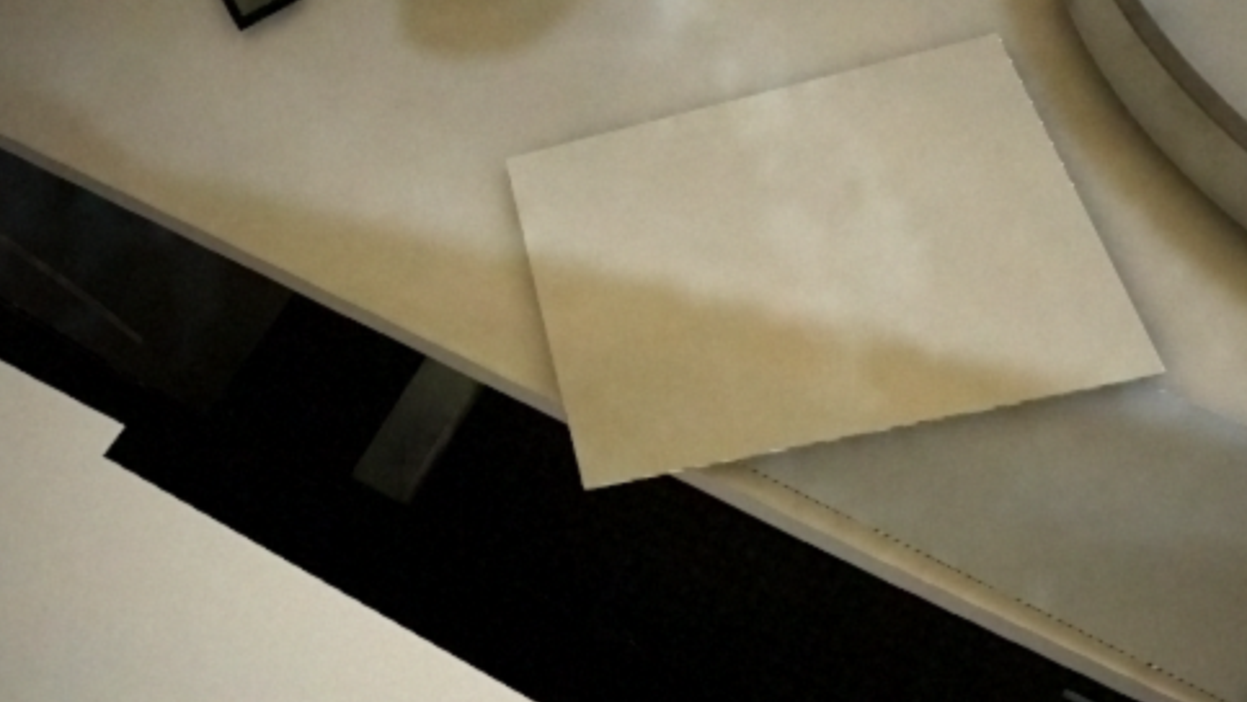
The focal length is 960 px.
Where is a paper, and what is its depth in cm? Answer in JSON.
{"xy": [750, 292], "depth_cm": 25.7}
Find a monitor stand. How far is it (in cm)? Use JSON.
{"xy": [1170, 96], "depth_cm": 24.8}
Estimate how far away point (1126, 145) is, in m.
0.265
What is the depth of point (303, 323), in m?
1.373
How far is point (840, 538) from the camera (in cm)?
23.6
